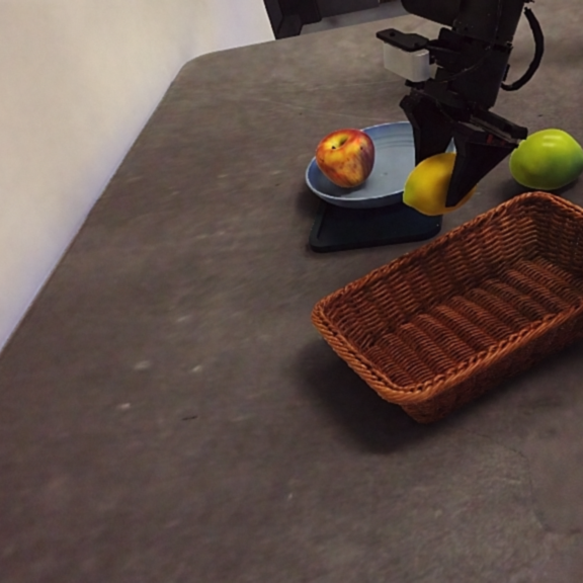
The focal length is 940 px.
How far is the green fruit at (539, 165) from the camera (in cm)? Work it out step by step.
True size ≈ 7.9 cm
Edge pixels: (519, 182), (574, 140)
Apparent size = √((574 − 519)² + (182 − 140)²) = 69 px
Distance = focal length × true size / apparent size = 940 × 7.9 / 69 = 107.6 cm
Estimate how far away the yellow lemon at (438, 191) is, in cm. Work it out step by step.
True size ≈ 5.6 cm
Edge pixels: (419, 163), (452, 210)
Apparent size = √((452 − 419)² + (210 − 163)²) = 57 px
Distance = focal length × true size / apparent size = 940 × 5.6 / 57 = 92.4 cm
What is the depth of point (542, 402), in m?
0.83
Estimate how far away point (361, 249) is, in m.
1.10
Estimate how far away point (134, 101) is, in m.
1.56
